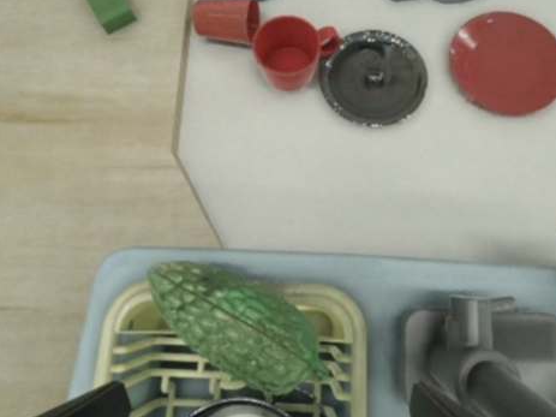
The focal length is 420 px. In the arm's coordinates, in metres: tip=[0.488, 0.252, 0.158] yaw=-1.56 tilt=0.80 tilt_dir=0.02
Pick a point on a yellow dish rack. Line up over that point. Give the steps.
Yellow dish rack: at (342, 316)
Where the gripper would land: (287, 353)
Offset right in the image: about 0.028 m
Offset up in the image: about 0.014 m
Image right, in the arm's axes = (cos(yaw), sin(yaw)) = (cos(-1.56), sin(-1.56)) = (0.011, -1.000)
Image up, in the arm's axes = (-sin(yaw), cos(yaw)) = (1.000, 0.011)
Move = offset right * image right + offset up * image up = 0.028 * (0.011, -1.000) + 0.014 * (1.000, 0.011) = (0.014, -0.028) m
Target = tip + move = (0.488, 0.252) + (0.014, -0.028) = (0.502, 0.224) m
Length of the move = sqrt(0.014^2 + (-0.028)^2) = 0.031 m
Lined up already (within 0.02 m)? 0.031 >= 0.02, so no
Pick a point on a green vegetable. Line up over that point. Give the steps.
Green vegetable: at (246, 351)
Where the gripper would land: (287, 353)
Offset right in the image: about -0.017 m
Offset up in the image: about 0.001 m
Image right, in the arm's axes = (cos(yaw), sin(yaw)) = (cos(-1.56), sin(-1.56)) = (0.011, -1.000)
Image up, in the arm's axes = (-sin(yaw), cos(yaw)) = (1.000, 0.011)
Move = offset right * image right + offset up * image up = -0.017 * (0.011, -1.000) + 0.001 * (1.000, 0.011) = (0.001, 0.017) m
Target = tip + move = (0.488, 0.252) + (0.001, 0.017) = (0.489, 0.269) m
Length of the move = sqrt(0.001^2 + 0.017^2) = 0.017 m
Lined up already (within 0.02 m)? 0.017 < 0.02, so yes
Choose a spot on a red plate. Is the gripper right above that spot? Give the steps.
Red plate: at (522, 49)
Where the gripper would land: (287, 353)
Offset right in the image: about 0.208 m
Offset up in the image: about 0.242 m
Image right, in the arm's axes = (cos(yaw), sin(yaw)) = (cos(-1.56), sin(-1.56)) = (0.011, -1.000)
Image up, in the arm's axes = (-sin(yaw), cos(yaw)) = (1.000, 0.011)
Move = offset right * image right + offset up * image up = 0.208 * (0.011, -1.000) + 0.242 * (1.000, 0.011) = (0.244, -0.205) m
Target = tip + move = (0.488, 0.252) + (0.244, -0.205) = (0.732, 0.047) m
Length of the move = sqrt(0.244^2 + (-0.205)^2) = 0.319 m
Lined up (within 0.02 m)? 0.319 >= 0.02, so no
